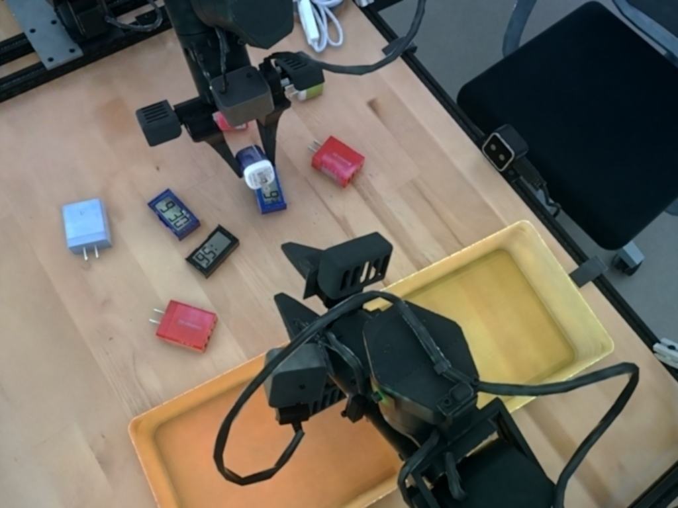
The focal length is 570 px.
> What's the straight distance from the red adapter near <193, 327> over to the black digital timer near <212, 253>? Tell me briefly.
Looks like 9.7cm.
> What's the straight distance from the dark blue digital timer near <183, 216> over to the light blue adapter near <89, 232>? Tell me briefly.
Looks like 10.8cm.
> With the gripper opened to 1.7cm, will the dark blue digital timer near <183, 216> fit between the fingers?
No.
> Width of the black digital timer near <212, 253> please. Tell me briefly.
Close to 3.4cm.
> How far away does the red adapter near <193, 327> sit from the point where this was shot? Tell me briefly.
The red adapter near <193, 327> sits about 63.8cm away.
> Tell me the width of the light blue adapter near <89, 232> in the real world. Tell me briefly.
4.7cm wide.
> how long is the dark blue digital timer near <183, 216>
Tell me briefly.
About 6.3cm.
